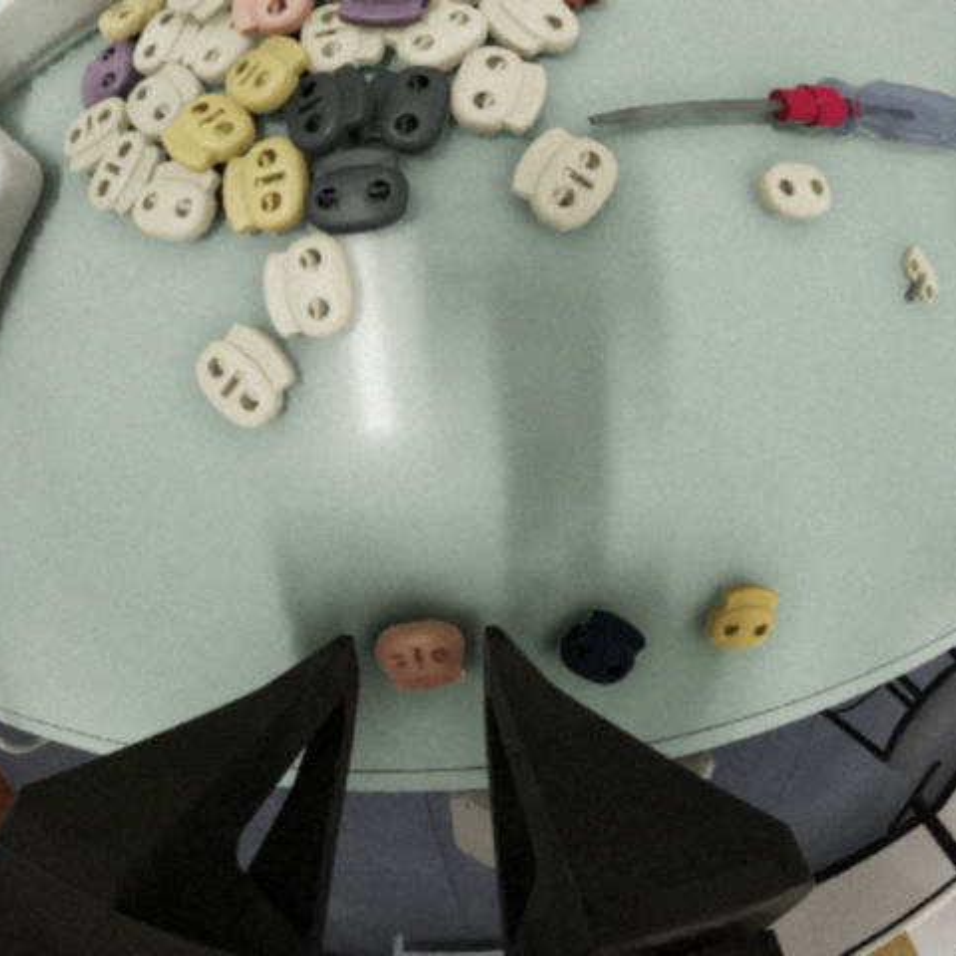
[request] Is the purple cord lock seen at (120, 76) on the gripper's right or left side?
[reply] left
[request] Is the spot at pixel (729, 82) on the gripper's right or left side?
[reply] right
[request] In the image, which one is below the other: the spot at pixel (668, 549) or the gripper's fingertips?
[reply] the gripper's fingertips
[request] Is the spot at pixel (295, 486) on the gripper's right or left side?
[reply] left
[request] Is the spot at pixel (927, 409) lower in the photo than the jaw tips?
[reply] nope
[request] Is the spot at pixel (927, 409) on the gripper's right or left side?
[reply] right
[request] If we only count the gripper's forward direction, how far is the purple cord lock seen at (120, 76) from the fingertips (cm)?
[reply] ~0.7 cm
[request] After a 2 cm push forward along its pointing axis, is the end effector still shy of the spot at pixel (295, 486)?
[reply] nope
